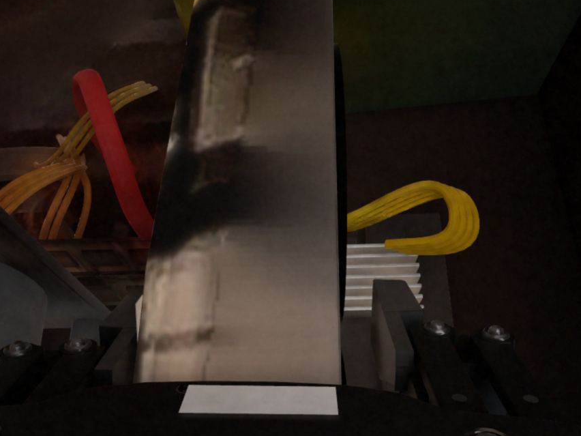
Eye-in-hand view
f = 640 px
[INFO] pixel (534, 361) → pixel (564, 266) length (inches): 1.6
[INFO] the red cable at (128, 190) → pixel (295, 420) length (inches): 5.4
[INFO] pixel (160, 179) → pixel (416, 4) length (inches): 4.9
[INFO] pixel (566, 336) → pixel (576, 102) length (inches): 3.6
[INFO] distance from camera to the red cable at (128, 190) (inches): 7.9
[INFO] further back: pixel (295, 420) or pixel (576, 102): pixel (576, 102)
